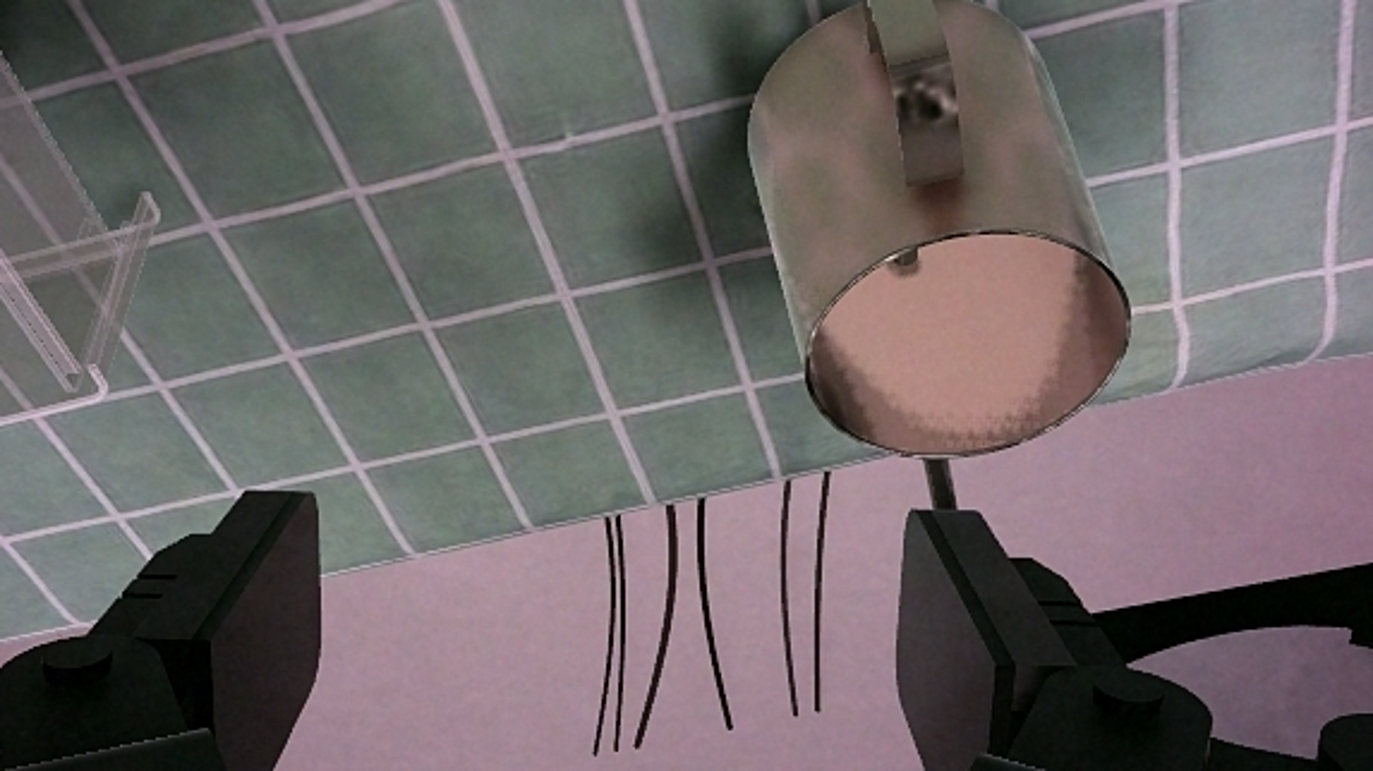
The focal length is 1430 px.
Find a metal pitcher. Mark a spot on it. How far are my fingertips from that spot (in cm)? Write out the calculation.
Where the fingertips would meet: at (608, 589), depth ≈ 15.2 cm
Metal pitcher: at (988, 240), depth ≈ 34.6 cm
Ahead = object depth - fingertip depth = 34.6 - 15.2 = 19.4 cm
Right of the fingertips ≈ 9.2 cm
Down from the fingertips ≈ -4.4 cm
Total distance = sqrt(ahead^2 + right^2 + down^2) = sqrt(19.4^2 + 9.2^2 + (-4.4)^2) = 21.9 cm
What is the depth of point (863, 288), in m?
0.345
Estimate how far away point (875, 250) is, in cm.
26.8
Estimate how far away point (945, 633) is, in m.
0.132
